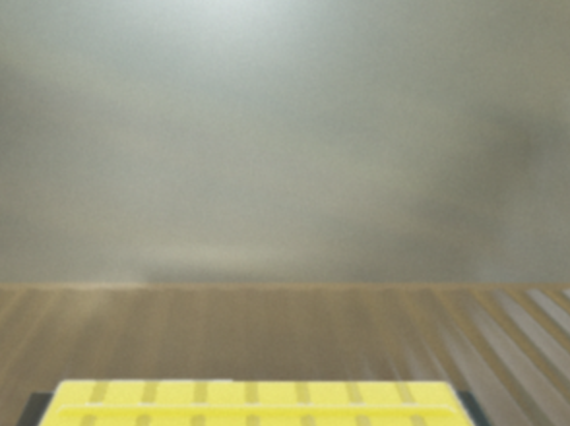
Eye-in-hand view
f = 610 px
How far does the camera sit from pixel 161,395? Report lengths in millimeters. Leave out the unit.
75
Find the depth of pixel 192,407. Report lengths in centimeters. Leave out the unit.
7.2
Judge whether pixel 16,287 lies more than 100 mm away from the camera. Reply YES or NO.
YES
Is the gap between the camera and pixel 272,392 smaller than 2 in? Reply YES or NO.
NO
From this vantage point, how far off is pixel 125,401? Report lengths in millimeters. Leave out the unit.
73
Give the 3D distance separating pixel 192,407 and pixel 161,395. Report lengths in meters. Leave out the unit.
0.005
